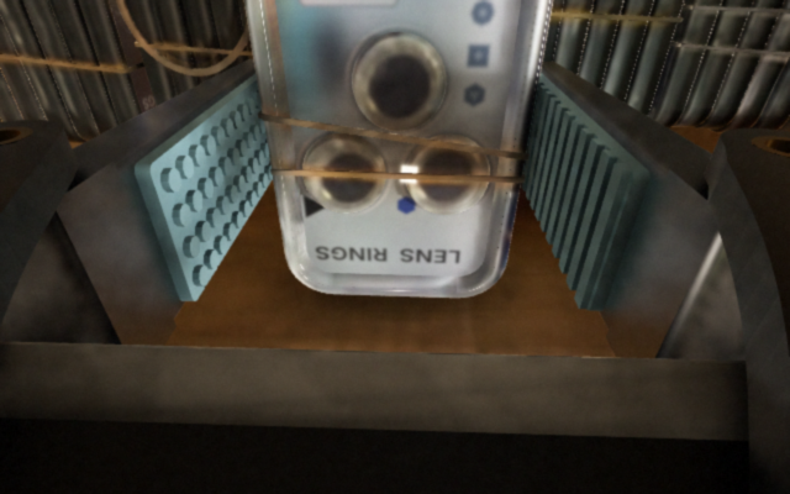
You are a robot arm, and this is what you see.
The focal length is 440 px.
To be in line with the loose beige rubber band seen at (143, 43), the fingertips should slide 3.4 in left.
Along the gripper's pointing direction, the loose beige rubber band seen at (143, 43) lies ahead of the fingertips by 1.9 in.
